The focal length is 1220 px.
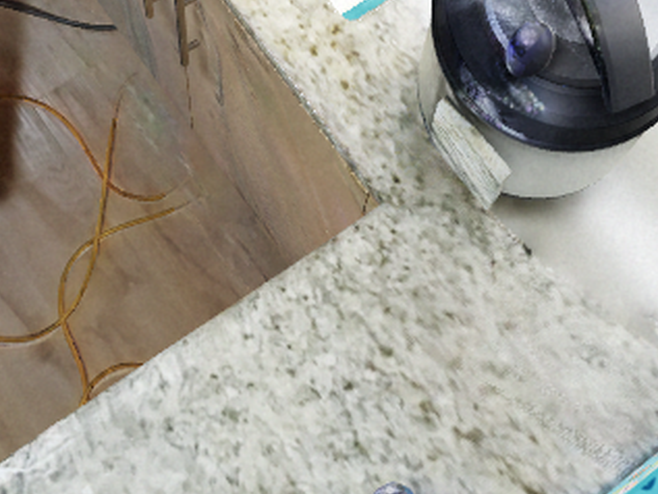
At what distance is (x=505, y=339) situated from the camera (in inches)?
49.69

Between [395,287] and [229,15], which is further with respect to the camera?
[229,15]

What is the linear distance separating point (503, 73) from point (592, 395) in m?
0.36

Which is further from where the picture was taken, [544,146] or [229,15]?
[229,15]

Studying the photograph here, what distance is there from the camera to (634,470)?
1232 millimetres

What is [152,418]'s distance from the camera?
1212mm

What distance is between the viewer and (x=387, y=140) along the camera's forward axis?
1.32 m

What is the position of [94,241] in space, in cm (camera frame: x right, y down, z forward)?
(-41.2, -0.9, 213.9)

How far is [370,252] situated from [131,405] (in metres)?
0.29

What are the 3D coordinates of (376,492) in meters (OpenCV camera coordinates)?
(0.047, 0.241, 1.183)

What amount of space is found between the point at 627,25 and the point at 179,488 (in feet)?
1.98

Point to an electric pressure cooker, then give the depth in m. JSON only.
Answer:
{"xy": [569, 32], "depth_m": 1.089}

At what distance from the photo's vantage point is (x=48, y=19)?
225.4 centimetres

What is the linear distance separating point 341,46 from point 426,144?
144mm

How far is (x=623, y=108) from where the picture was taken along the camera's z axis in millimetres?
1087

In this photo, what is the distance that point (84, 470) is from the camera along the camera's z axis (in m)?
1.19

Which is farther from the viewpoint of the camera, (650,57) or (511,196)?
(511,196)

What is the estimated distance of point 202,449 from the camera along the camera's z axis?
47.50 inches
